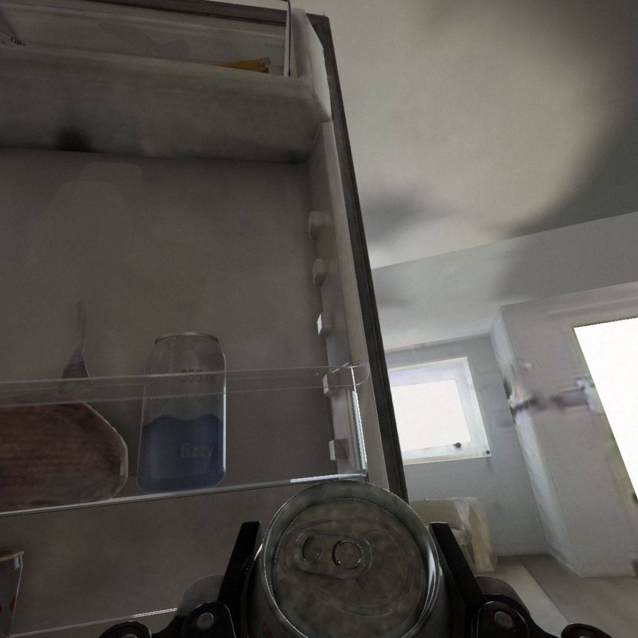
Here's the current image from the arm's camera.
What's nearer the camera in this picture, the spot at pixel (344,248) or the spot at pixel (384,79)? the spot at pixel (344,248)
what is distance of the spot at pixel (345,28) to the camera That's 1490 mm.
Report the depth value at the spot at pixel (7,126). I'd estimate 404 mm.
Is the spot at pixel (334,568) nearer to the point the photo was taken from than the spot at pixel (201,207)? yes
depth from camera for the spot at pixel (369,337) 366 mm, roughly.
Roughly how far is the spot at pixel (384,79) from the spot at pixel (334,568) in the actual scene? Somewhere around 1995 mm.
